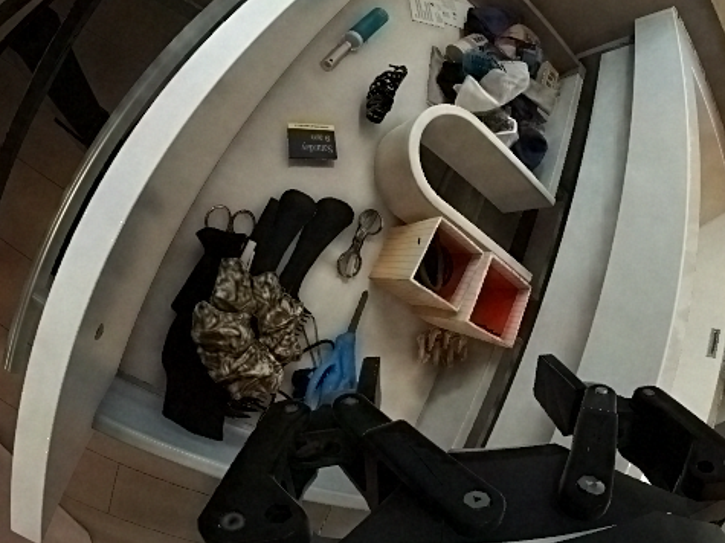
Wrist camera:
Q: How far left/right, up/down and in/out from the fingertips is the folding scissors located at (360, 229) (cm)? No need to be exact.
A: 7 centimetres to the left / 5 centimetres up / 21 centimetres forward
Q: fingertips to the patterned scrunchie located at (219, 334) under 10 centimetres?
A: nope
Q: From the jaws, how far left or right is the open box located at (499, 308) (cm)? No need to be exact.
A: 8 centimetres to the right
Q: Along the approach vector, what's the offset from the TCP to the blue scissors located at (344, 353) (cm)? No need to be exact.
A: 17 centimetres
Q: What's the sideways correction so the jaws line up with the blue scissors located at (344, 353) (cm)? No need to be exact.
A: 8 centimetres to the left
